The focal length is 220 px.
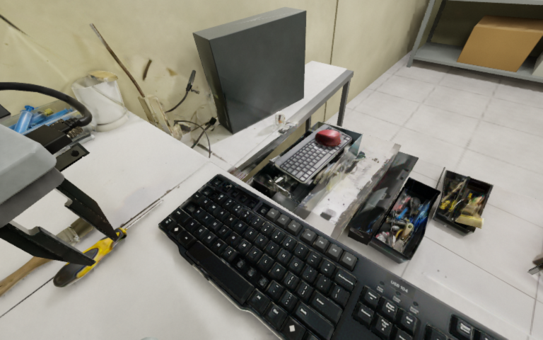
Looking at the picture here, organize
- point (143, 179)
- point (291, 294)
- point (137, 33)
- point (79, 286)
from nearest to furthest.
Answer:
1. point (291, 294)
2. point (79, 286)
3. point (143, 179)
4. point (137, 33)

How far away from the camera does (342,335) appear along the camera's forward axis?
23.0 cm

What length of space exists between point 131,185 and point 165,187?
70 millimetres

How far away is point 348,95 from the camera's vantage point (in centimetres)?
180.1

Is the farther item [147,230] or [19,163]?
[147,230]

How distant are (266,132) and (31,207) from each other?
0.610 m

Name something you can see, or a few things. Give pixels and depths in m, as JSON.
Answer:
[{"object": "black tool caddy", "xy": [453, 179], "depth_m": 1.203}, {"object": "wooden paintbrush", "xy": [18, 275], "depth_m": 0.308}, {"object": "black toolbox", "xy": [389, 251], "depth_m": 0.916}, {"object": "small grey keyboard", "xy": [314, 156], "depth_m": 0.747}, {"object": "black keyboard", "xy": [359, 302], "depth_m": 0.247}, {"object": "yellow black screwdriver", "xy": [59, 280], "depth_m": 0.284}]

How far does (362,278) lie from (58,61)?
2.458 feet

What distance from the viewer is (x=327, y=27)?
119.9cm

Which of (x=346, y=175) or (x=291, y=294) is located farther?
(x=346, y=175)

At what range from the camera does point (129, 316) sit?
0.271m

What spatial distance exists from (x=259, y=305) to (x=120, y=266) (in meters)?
0.215

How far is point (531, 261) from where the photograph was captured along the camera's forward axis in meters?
0.915

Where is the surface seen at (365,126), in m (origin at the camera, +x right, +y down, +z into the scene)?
(0.703, -0.324, 1.627)

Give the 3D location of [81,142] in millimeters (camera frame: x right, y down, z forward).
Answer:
(-456, -67, 525)

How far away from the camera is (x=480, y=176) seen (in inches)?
48.66

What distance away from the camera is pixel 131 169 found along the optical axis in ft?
1.497

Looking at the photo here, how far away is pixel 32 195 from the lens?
122 mm
